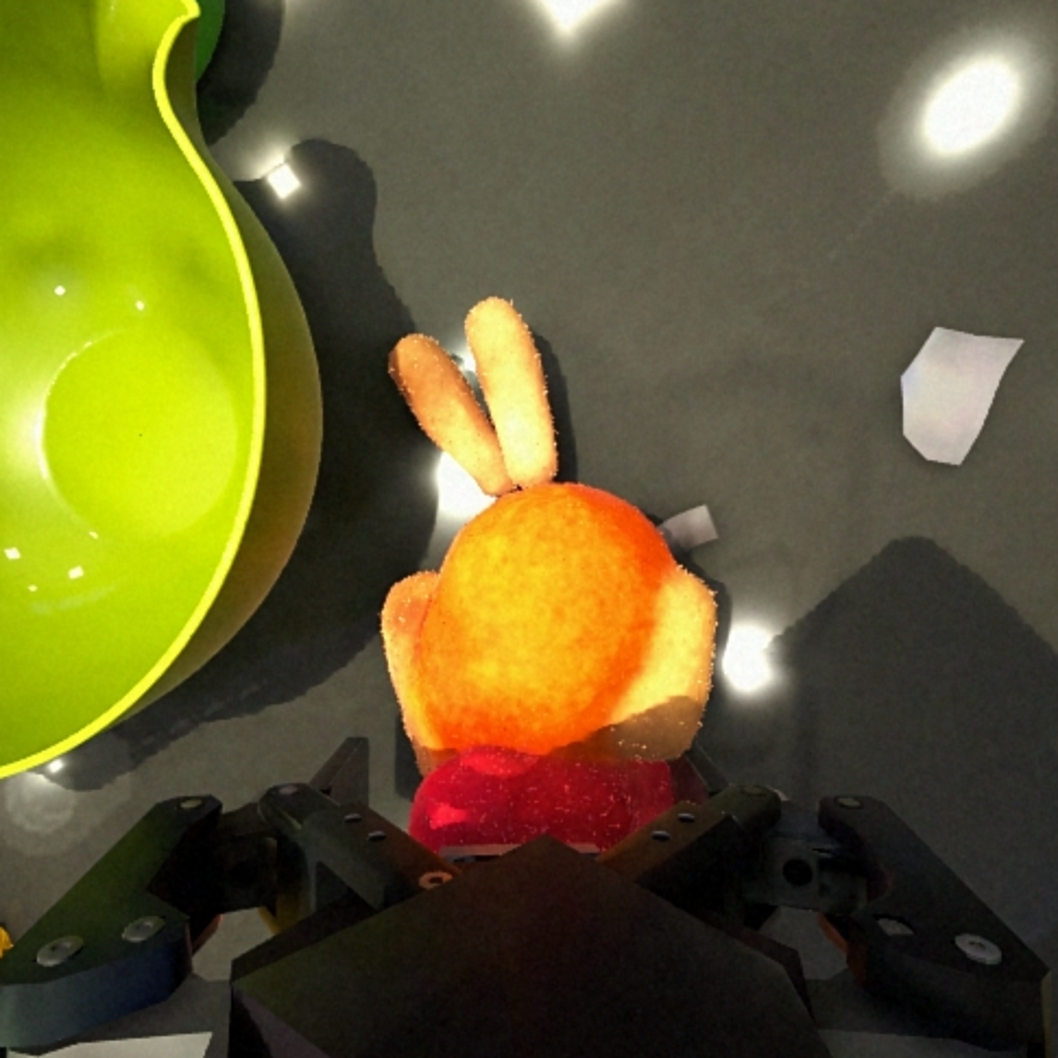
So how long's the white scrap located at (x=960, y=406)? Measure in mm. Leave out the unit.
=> 40
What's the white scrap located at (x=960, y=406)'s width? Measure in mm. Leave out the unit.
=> 28
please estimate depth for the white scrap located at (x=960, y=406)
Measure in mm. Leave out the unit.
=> 210
